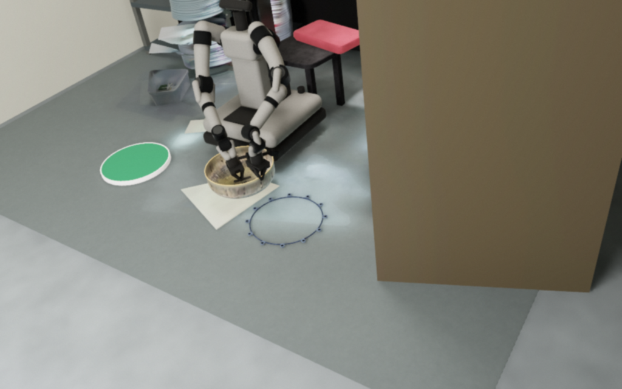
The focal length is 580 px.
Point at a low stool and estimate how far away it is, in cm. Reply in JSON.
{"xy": [290, 52], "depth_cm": 314.4}
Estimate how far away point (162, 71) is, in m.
3.85
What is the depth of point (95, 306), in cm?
229.8
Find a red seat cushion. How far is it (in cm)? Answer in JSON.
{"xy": [338, 37], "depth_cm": 308.7}
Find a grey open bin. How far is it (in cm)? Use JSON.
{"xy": [163, 75], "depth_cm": 386.5}
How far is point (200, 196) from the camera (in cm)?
280.1
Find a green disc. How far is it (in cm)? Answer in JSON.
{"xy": [115, 169], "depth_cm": 306.2}
